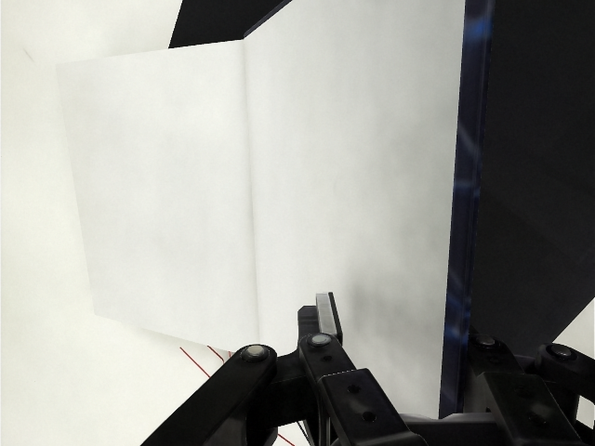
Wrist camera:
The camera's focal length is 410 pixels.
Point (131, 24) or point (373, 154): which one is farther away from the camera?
Point (131, 24).
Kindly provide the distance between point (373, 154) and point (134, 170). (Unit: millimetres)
251 mm.
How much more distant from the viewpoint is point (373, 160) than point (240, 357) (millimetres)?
29 mm.
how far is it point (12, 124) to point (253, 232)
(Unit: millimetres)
344 mm.
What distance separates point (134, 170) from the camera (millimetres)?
334 mm.
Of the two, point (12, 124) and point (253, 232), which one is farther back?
Point (12, 124).
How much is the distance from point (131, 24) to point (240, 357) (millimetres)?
355 mm.
